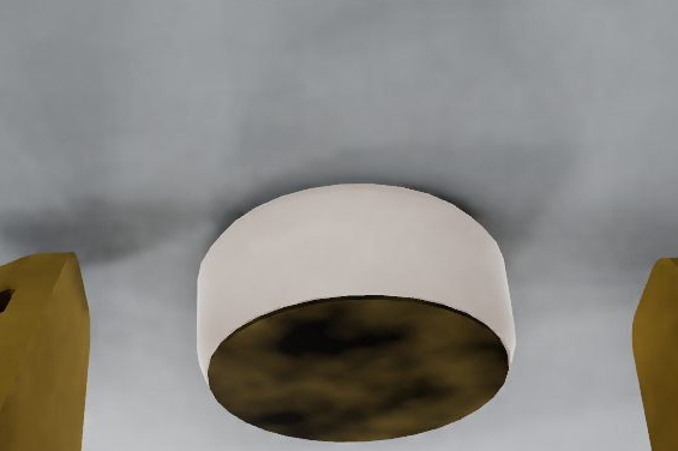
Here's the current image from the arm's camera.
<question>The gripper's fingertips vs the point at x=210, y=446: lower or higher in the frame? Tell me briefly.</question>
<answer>The gripper's fingertips are higher in the frame.</answer>
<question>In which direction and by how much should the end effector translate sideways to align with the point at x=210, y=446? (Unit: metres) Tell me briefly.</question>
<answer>About 0.020 metres to the left, I think.</answer>
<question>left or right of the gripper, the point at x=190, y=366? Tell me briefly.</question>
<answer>Left for the point at x=190, y=366.</answer>
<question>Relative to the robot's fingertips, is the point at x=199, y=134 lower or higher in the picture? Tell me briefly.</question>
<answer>The point at x=199, y=134 is higher in the picture.</answer>
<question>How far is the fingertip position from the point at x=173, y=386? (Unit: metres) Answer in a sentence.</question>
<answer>It measures 0.042 metres.</answer>
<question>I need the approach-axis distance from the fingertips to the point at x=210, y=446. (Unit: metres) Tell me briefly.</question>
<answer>Something like 0.014 metres.</answer>
